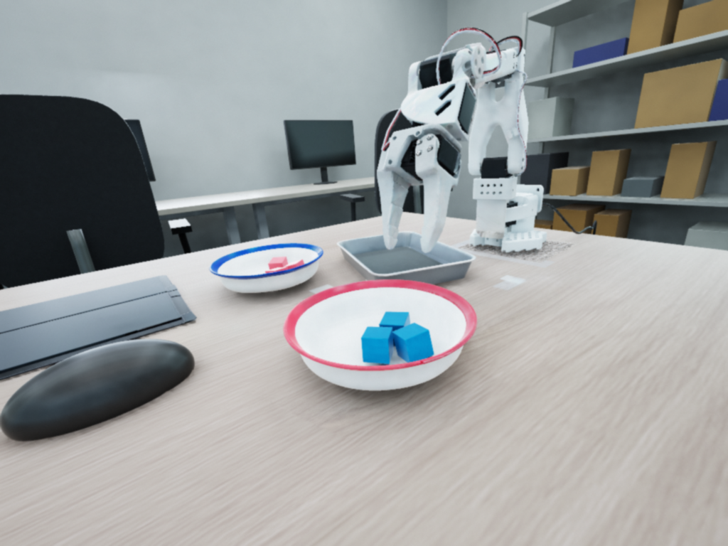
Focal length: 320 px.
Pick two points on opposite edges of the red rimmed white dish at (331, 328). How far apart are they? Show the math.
Actual size ≈ 12.8 cm
Edge pixels: (283, 334), (473, 334)
Size in the image = 473 − 283 = 190 px
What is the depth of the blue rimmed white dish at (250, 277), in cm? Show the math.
Actual size ≈ 11.5 cm
Edge pixels: (217, 275), (318, 261)
Size in the image = √((318 − 217)² + (275 − 261)²) = 102 px
Distance from the camera = focal length × actual size ÷ size in the image = 320 × 11.5 ÷ 102 = 36.1 cm
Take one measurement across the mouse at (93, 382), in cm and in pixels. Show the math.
Actual size ≈ 5.0 cm
Edge pixels: (82, 352), (107, 420)
Size in the image = √((107 − 82)² + (420 − 352)²) = 72 px
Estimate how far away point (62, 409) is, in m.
0.196
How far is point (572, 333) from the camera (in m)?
0.265
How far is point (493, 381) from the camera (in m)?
0.218
